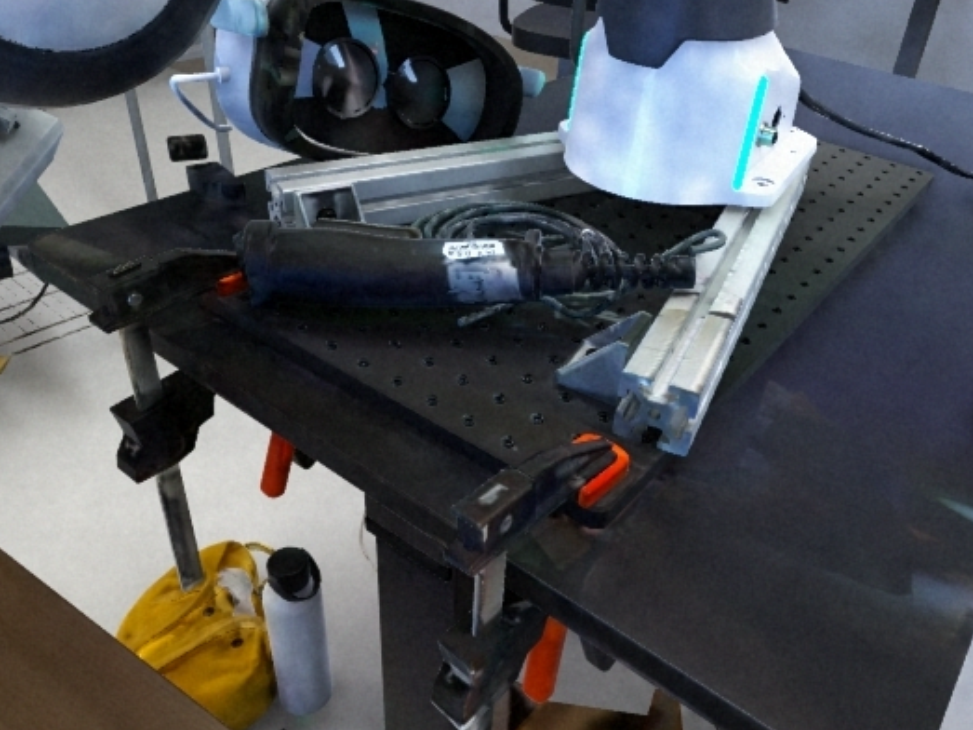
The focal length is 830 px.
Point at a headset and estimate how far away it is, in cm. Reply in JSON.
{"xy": [399, 95], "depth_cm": 62.0}
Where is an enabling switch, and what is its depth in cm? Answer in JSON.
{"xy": [445, 265], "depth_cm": 46.3}
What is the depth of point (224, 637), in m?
1.095
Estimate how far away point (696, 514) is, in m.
0.404
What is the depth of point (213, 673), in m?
1.060
